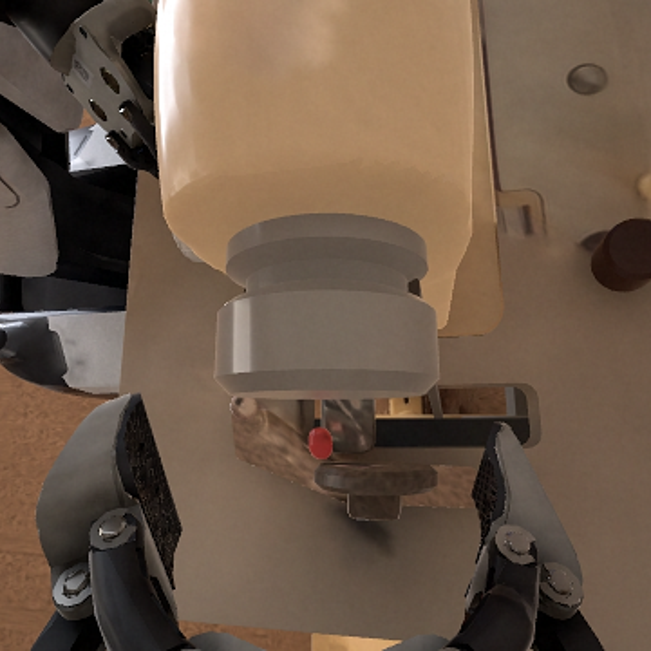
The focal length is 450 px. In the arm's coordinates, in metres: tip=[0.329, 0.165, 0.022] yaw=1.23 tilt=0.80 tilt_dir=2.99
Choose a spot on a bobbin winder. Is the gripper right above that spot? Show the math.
Bobbin winder: at (270, 445)
Where the gripper would land: (363, 414)
Error right in the picture ≈ -0.072 m
Error up in the picture ≈ -0.021 m
Picture right, in the arm's axes = (cos(yaw), sin(yaw)) = (cos(1.23), sin(1.23)) = (0.334, 0.942)
Picture up, in the arm's axes = (-sin(yaw), cos(yaw)) = (-0.942, 0.334)
Move = error right × picture right + error up × picture up = -0.072 × (0.334, 0.942) + (-0.021) × (-0.942, 0.334) = (-0.004, -0.075) m
New position = tip + move = (0.329, 0.165) + (-0.004, -0.075) = (0.325, 0.090) m
Length of the move = √((-0.004)² + (-0.075)²) = 0.075 m
Lined up (within 0.02 m)? 0.075 ≥ 0.02, so no
